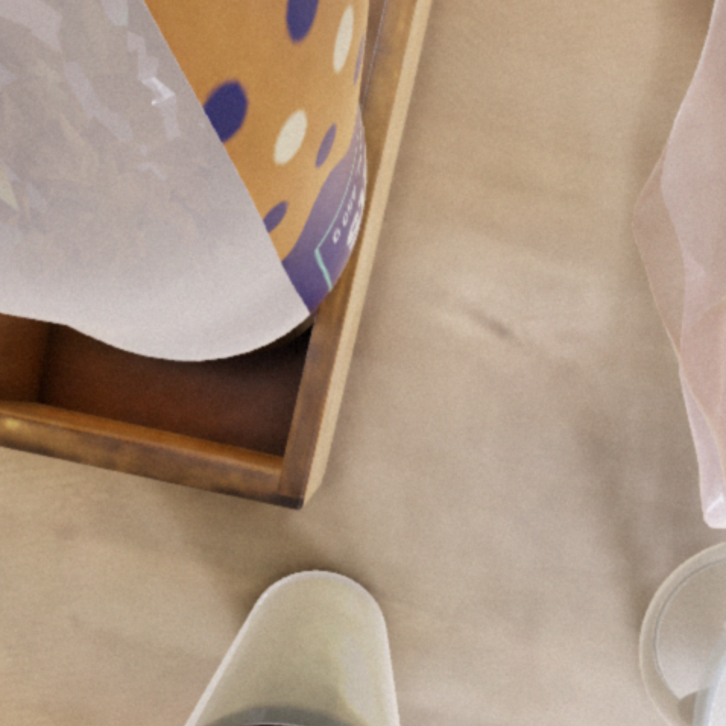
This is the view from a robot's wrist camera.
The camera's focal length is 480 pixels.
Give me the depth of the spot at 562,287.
~17.1 cm

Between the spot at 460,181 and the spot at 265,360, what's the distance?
~8.8 cm

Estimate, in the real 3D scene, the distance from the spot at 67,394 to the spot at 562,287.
~16.8 cm

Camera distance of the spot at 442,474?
~16.3 cm

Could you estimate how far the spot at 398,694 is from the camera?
~15.2 cm

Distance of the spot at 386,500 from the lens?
~16.2 cm

